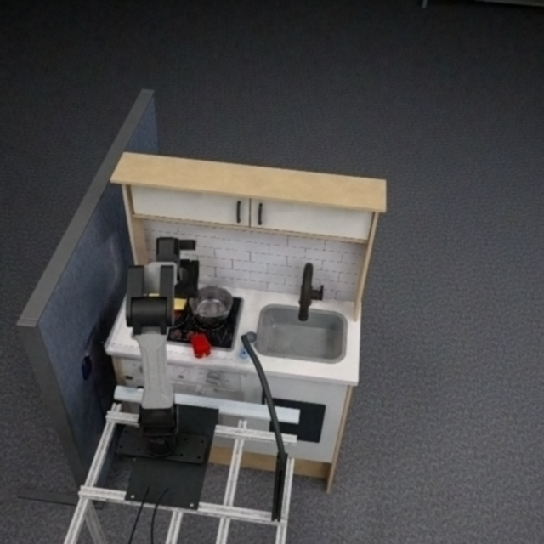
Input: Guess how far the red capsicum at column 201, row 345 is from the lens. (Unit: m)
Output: The z-distance from the camera to the red capsicum at column 201, row 345 is 1.65 meters.
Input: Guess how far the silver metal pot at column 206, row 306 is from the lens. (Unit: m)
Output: The z-distance from the camera to the silver metal pot at column 206, row 306 is 1.80 meters.
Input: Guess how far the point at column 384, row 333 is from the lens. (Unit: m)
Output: The z-distance from the camera to the point at column 384, row 333 is 2.59 meters.
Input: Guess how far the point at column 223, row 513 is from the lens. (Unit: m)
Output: The z-distance from the camera to the point at column 223, row 513 is 1.38 meters.
